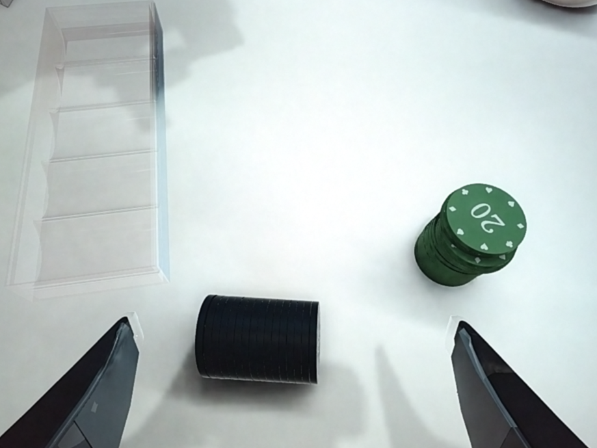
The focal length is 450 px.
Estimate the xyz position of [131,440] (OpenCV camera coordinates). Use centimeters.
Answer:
(-7.9, 10.2, 21.3)

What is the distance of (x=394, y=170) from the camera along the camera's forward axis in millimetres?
288

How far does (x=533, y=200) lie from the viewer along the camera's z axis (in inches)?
11.03

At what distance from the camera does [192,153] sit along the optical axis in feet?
0.948

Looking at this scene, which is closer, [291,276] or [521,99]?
[291,276]

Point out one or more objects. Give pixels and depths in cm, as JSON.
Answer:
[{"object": "black chips", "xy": [263, 335], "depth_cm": 19.9}, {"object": "green chips", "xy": [424, 250], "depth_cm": 24.0}, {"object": "stacked green chip", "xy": [486, 218], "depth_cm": 21.5}, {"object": "clear plastic tray", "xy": [58, 244], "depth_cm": 25.2}]

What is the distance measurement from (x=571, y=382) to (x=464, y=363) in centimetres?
16.2

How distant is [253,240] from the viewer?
0.262m

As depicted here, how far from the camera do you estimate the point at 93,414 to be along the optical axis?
9.7 centimetres

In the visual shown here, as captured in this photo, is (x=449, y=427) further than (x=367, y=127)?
No

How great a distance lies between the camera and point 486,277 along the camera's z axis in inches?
10.06

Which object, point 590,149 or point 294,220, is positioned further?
point 590,149

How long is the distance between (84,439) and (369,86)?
11.17 inches

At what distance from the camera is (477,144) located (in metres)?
0.299

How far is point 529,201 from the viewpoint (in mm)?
280

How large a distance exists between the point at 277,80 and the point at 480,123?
145 mm

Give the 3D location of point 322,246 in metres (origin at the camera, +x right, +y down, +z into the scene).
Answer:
(0.014, 0.013, 0.261)

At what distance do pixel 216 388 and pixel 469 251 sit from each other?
141 millimetres
